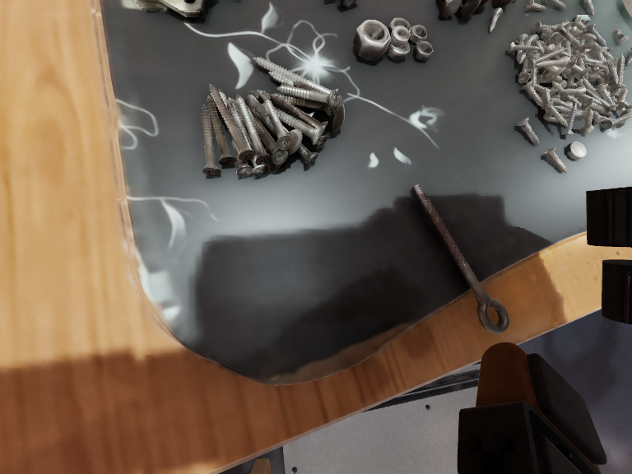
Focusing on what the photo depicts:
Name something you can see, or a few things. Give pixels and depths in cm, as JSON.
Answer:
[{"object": "eye bolt", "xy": [484, 304], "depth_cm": 11.9}]

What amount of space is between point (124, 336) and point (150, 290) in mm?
31

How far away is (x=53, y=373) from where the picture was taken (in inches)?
4.05

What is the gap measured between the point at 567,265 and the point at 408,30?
7.08 inches

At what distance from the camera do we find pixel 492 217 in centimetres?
13.7

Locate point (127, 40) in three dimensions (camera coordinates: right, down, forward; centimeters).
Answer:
(-9.9, -10.3, 12.6)

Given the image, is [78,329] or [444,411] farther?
[444,411]

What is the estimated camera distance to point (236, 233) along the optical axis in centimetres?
11.2

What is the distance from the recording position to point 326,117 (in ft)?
0.422

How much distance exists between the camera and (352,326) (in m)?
0.110

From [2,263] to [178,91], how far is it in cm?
11.4

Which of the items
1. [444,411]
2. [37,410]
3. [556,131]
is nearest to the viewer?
[37,410]

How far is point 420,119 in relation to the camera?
0.147 m

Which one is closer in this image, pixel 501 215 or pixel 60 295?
pixel 60 295

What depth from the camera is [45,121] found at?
12.7cm

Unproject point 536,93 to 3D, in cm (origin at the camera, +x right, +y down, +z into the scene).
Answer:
(14.7, -9.6, 16.0)

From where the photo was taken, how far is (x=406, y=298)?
0.387 ft

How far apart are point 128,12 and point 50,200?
0.355 feet
